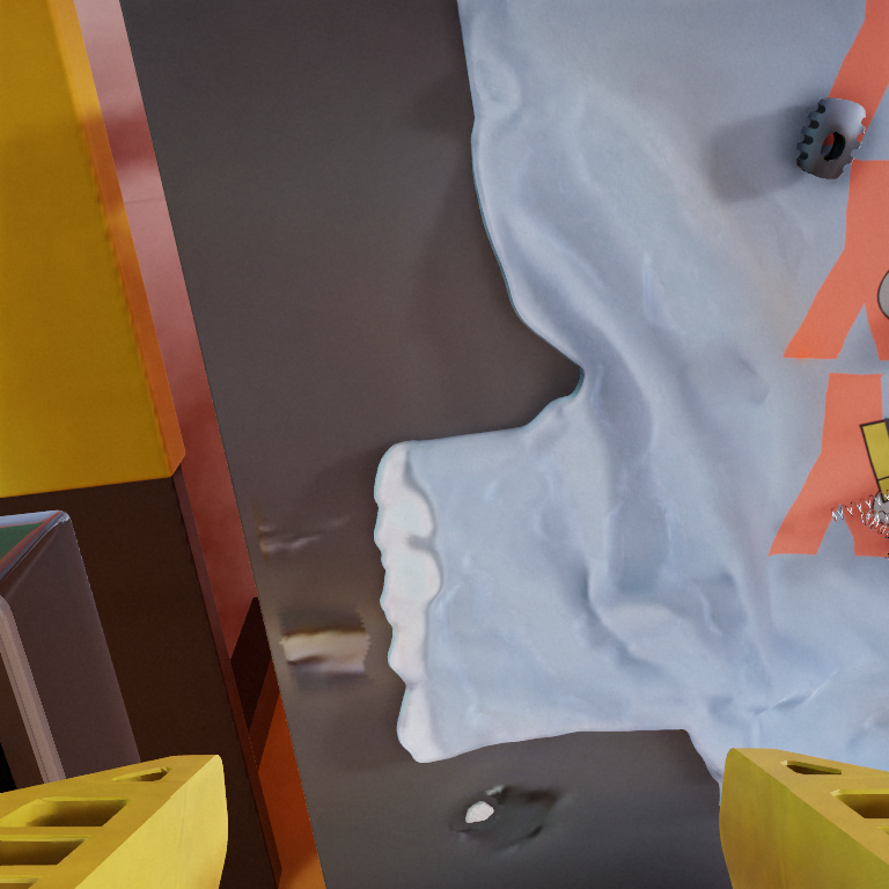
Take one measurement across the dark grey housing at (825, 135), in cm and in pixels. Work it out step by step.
True size ≈ 1.7 cm
Edge pixels: (801, 127), (860, 147)
Size in pixels = √((860 - 801)² + (147 - 127)²) = 62 px
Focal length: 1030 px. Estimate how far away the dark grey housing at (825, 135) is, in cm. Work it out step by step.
Distance from the camera = focal length × true size / size in pixels = 1030 × 1.7 / 62 = 28.2 cm
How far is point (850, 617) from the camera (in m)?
0.346
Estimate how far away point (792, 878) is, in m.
0.113
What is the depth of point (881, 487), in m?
0.329
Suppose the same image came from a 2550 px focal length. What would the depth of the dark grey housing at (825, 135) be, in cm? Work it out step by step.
Distance from the camera = focal length × true size / size in pixels = 2550 × 1.7 / 62 = 69.9 cm
